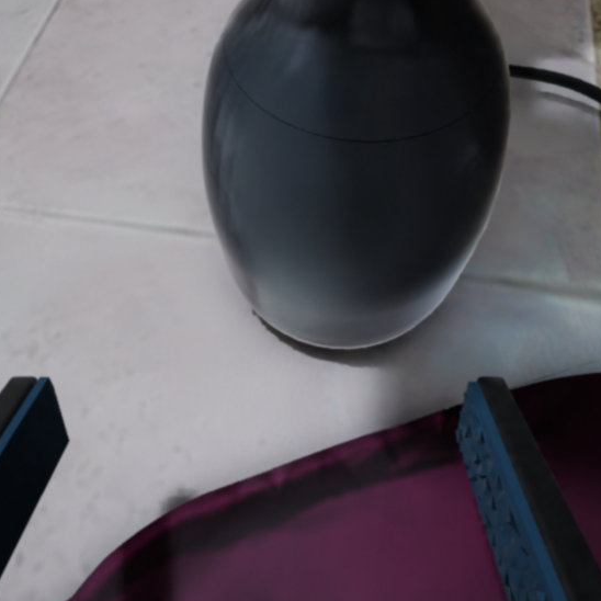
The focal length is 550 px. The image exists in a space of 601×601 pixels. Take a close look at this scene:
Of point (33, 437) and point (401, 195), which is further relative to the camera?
point (401, 195)

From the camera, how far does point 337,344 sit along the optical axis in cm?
20.9

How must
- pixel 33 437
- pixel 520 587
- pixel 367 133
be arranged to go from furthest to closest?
pixel 367 133
pixel 33 437
pixel 520 587

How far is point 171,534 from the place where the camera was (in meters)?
0.172

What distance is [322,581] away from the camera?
0.164 m

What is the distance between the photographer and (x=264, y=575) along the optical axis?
0.167 metres

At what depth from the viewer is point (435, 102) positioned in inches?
6.15

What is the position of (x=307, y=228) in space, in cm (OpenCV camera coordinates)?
(0.2, -2.2, 17.0)

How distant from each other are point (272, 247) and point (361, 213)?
0.100 feet

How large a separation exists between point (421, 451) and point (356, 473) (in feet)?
0.076

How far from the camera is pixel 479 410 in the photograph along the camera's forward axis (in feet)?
0.377

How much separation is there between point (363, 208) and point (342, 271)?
21 mm

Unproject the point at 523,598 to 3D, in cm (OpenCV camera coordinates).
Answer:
(3.7, 4.9, 8.9)

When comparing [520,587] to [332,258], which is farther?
[332,258]

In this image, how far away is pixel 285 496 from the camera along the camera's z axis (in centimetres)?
17.8

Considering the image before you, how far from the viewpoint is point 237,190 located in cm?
17.7

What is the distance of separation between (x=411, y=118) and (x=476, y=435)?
0.090 meters
